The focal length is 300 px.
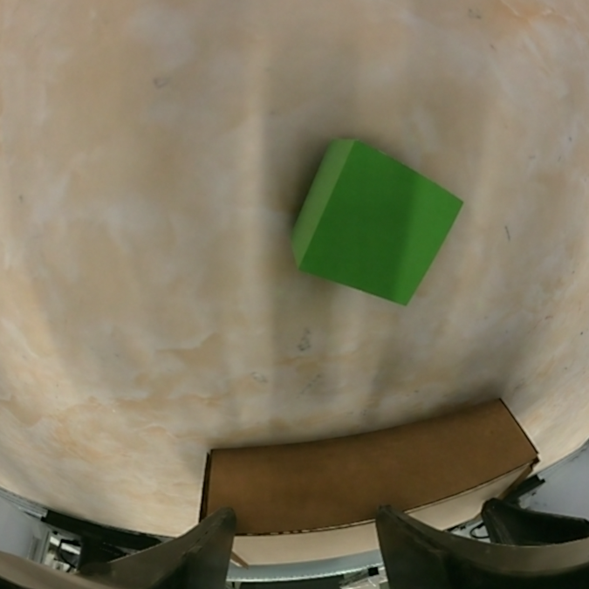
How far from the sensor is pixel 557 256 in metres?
0.102

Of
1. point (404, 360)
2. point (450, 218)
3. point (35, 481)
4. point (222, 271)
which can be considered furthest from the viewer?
point (35, 481)

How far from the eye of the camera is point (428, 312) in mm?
108

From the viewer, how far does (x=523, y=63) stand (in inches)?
2.35

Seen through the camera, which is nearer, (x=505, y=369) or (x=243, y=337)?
(x=243, y=337)

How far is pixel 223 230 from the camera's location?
0.085 metres

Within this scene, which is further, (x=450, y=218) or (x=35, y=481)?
(x=35, y=481)

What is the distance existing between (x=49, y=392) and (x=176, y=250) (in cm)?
11.6

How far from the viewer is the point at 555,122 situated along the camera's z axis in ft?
0.231

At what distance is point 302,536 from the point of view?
10.5cm

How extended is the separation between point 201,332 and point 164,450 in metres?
0.093

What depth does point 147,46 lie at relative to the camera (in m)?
0.054

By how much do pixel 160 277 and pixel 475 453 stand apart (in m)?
0.169

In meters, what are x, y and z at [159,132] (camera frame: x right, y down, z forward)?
(-0.037, -0.045, 0.068)

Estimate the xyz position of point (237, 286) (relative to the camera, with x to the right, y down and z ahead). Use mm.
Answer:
(-18, -3, 95)

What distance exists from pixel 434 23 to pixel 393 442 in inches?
7.09

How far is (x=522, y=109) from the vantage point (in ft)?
0.227

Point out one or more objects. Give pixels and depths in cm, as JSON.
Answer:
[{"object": "small green cube", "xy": [404, 215], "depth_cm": 6.3}]
